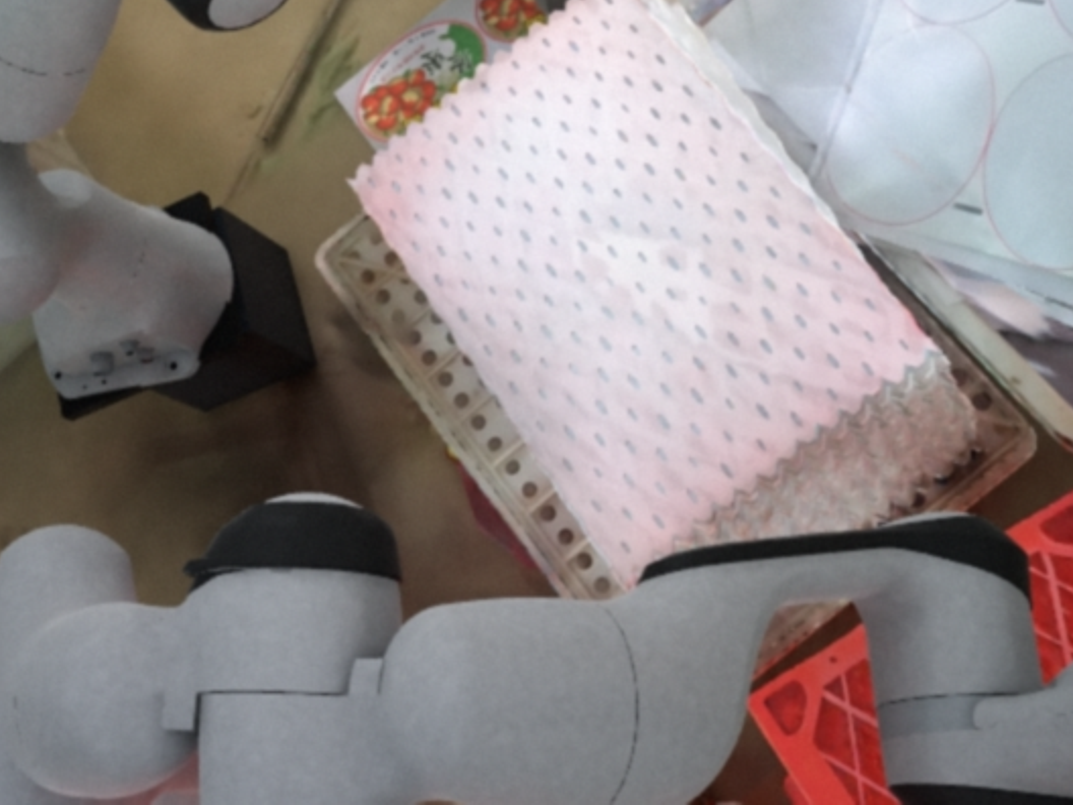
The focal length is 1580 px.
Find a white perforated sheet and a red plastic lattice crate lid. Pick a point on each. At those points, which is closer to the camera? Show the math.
White perforated sheet: at (738, 454), depth ≈ 103.6 cm
Red plastic lattice crate lid: at (852, 645), depth ≈ 115.1 cm
Comparison: 103.6 < 115.1
Answer: white perforated sheet
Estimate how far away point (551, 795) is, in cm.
77.6
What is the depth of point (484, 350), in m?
1.13
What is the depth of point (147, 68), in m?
1.89
